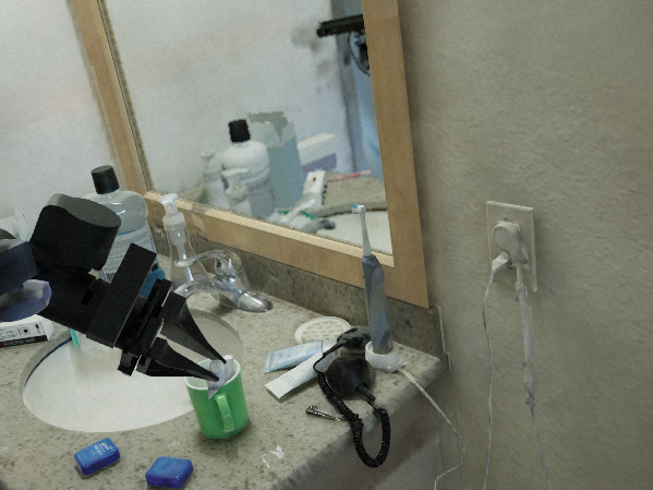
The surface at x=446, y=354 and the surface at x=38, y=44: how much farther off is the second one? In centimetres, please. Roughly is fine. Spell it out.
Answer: Thirty-nine centimetres
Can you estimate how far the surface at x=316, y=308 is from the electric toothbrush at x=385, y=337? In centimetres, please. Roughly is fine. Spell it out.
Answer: Twenty-three centimetres
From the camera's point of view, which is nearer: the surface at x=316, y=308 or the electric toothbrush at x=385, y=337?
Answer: The electric toothbrush at x=385, y=337
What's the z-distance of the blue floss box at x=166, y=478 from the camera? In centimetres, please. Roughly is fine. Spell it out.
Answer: Ninety centimetres
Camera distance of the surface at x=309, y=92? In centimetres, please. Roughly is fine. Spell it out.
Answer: One hundred nine centimetres
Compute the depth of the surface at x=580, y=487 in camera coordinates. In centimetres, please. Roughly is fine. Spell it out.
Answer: One hundred centimetres
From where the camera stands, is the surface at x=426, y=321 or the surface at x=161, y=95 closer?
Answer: The surface at x=426, y=321
